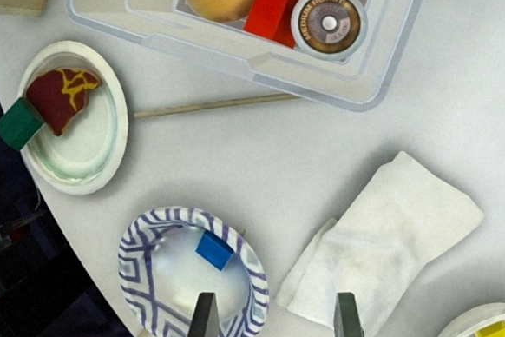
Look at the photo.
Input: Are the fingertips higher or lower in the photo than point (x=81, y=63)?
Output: The fingertips are lower in the photo.
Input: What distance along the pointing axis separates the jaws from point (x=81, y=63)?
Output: Around 20.1 centimeters forward.
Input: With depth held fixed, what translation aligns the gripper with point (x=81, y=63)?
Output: Move 18.9 centimeters to the left and 8.8 centimeters up to align with point (x=81, y=63).
